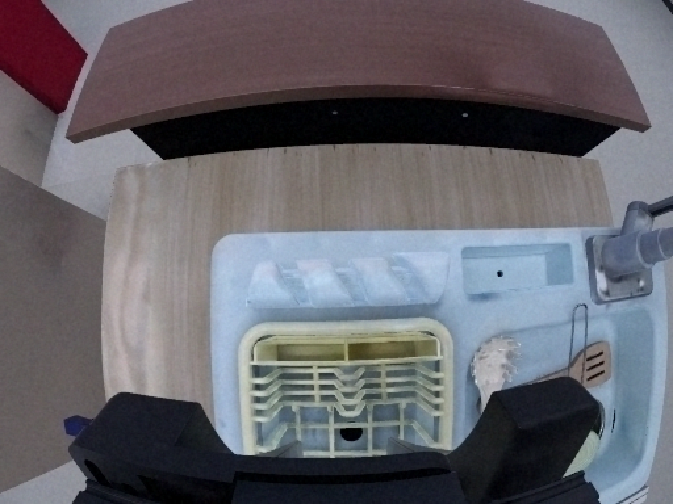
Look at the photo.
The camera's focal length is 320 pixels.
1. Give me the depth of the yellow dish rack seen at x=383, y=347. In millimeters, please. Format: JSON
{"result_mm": 222}
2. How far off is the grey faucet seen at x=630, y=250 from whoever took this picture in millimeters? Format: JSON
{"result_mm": 157}
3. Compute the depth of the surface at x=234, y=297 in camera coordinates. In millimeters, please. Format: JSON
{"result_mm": 198}
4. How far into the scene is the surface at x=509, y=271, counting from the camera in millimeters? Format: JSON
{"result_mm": 234}
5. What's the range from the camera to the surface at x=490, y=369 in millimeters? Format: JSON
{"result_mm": 210}
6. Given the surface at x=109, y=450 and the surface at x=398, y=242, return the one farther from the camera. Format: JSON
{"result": "surface at x=398, y=242"}
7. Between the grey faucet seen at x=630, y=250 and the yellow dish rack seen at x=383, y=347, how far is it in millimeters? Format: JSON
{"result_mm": 193}
